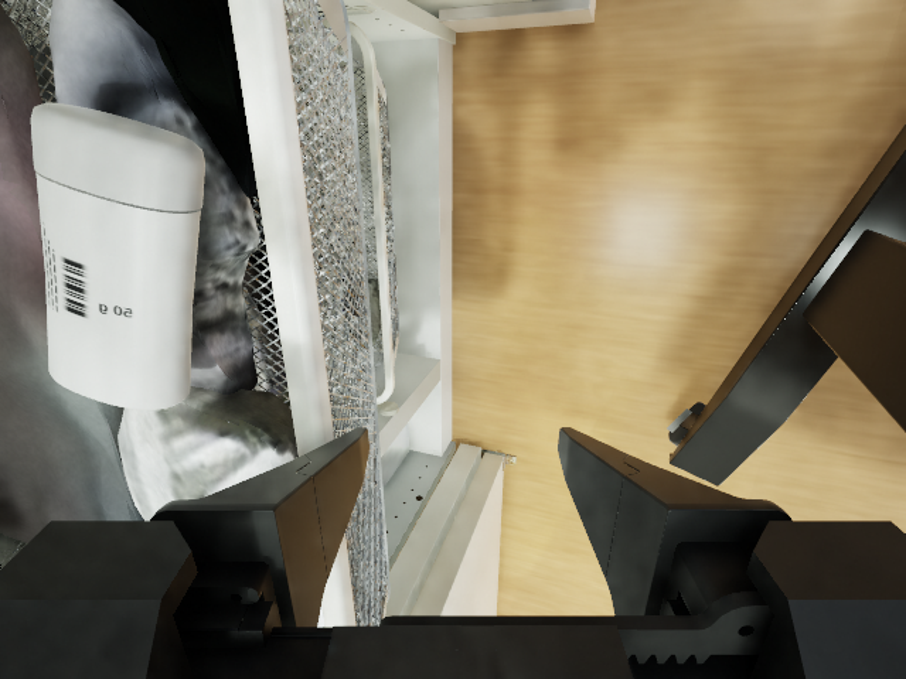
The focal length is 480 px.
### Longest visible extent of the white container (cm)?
10.9

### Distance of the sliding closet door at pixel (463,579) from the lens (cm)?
68.9

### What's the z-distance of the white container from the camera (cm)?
16.5

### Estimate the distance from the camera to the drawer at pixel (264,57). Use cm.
11.0

